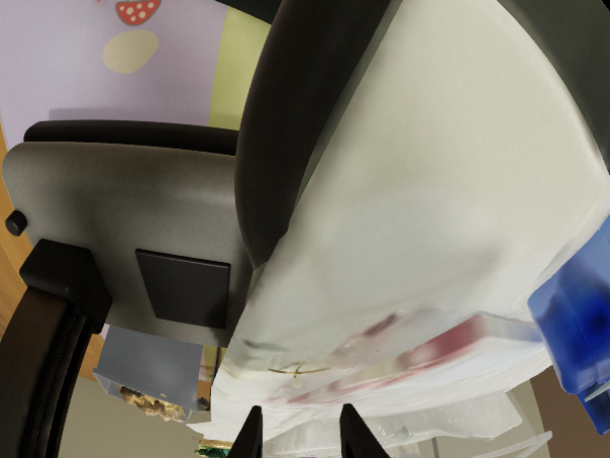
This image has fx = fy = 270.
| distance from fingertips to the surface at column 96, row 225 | 38.2 centimetres |
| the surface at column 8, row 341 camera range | 22.9 centimetres |
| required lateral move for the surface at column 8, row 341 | Left |
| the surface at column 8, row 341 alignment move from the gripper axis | 42.0 centimetres to the left and 12.7 centimetres down |
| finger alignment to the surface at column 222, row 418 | 6.7 centimetres to the left and 13.5 centimetres down |
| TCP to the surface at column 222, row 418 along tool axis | 7.0 centimetres |
